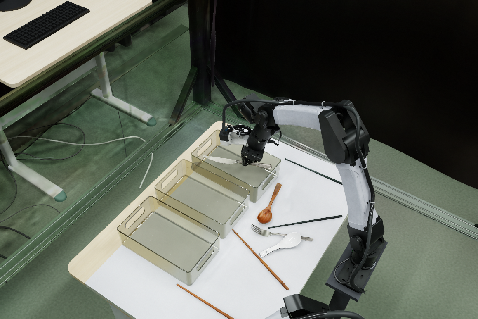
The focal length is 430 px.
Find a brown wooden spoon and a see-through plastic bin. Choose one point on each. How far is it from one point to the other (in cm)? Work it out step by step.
Brown wooden spoon: at (267, 215), depth ~ 133.3 cm
See-through plastic bin: at (156, 233), depth ~ 129.4 cm
Difference across the image ~ 34.1 cm
Depth difference = 133.3 - 129.4 = 3.9 cm
Total distance = sqrt(difference across the image**2 + depth difference**2) = sqrt(34.1**2 + 3.9**2) = 34.3 cm
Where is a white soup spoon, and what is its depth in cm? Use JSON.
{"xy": [285, 242], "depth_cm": 126.8}
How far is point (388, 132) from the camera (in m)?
2.367
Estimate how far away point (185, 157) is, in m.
1.530
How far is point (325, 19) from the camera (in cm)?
217.0
